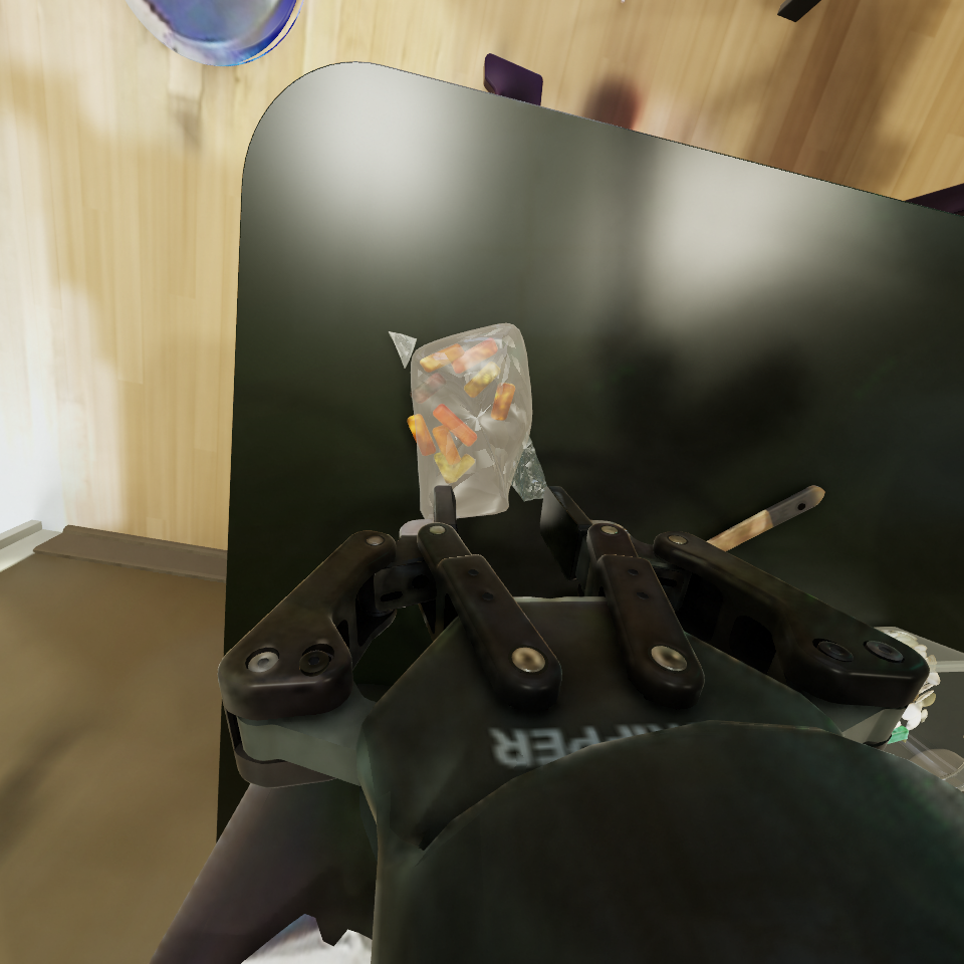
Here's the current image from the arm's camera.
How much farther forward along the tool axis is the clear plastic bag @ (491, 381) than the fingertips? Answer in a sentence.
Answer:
Along the gripper's pointing direction, the clear plastic bag @ (491, 381) lies ahead of the fingertips by 11.9cm.
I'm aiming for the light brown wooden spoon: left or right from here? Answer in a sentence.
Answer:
For alignment with the light brown wooden spoon, the direction of travel is right.
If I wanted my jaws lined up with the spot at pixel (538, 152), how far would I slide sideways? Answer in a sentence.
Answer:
Compared with the fingertips, the spot at pixel (538, 152) sits off to the side by 4.6cm right.
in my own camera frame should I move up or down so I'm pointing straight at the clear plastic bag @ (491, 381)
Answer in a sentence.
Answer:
To aim directly at the clear plastic bag @ (491, 381), the end effector must shift, in its own camera frame, up.
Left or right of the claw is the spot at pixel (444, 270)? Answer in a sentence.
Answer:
The spot at pixel (444, 270) is positioned to the gripper's left.
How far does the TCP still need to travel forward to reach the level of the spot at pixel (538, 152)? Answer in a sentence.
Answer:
The remaining forward travel before the fingers are even with the spot at pixel (538, 152) is 15.6cm.
